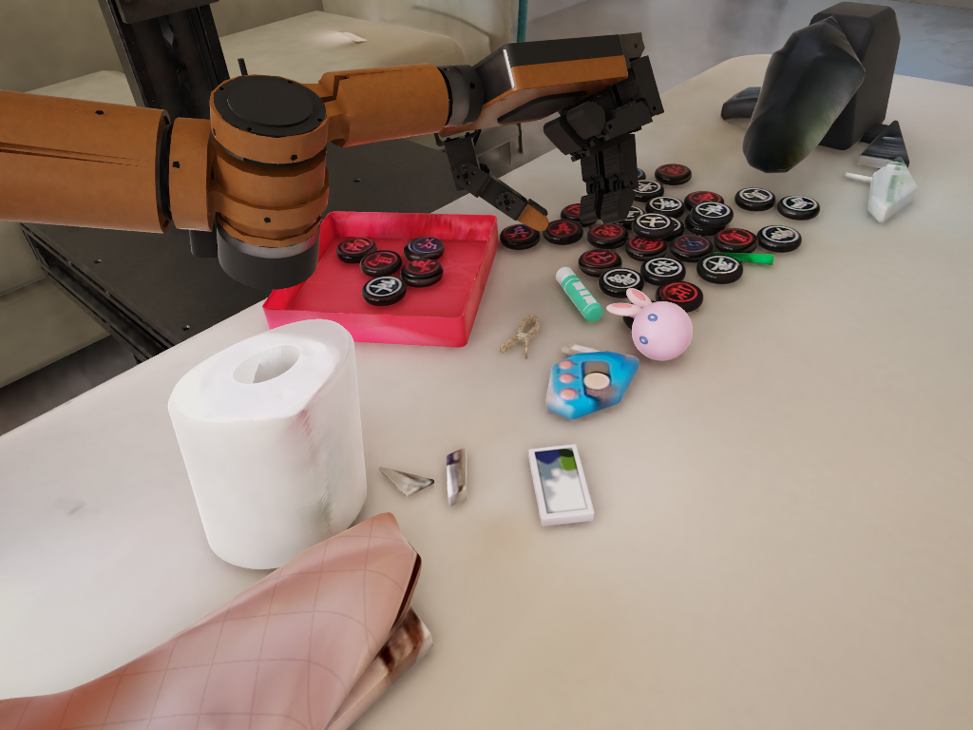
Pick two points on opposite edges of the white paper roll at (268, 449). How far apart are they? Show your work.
Real size ~ 11.1 cm
Opposite edges: (188, 474), (360, 422)
Size in the image = sqrt((360 - 188)**2 + (474 - 422)**2) = 180 px
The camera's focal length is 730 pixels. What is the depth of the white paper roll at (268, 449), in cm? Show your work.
Distance = focal length * real size / size in the image = 730 * 11.1 / 180 = 45.0 cm
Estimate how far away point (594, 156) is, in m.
0.70
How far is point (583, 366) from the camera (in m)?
0.61
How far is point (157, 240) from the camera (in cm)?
99.8
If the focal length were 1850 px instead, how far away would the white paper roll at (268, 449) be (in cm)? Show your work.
Distance = focal length * real size / size in the image = 1850 * 11.1 / 180 = 114.1 cm
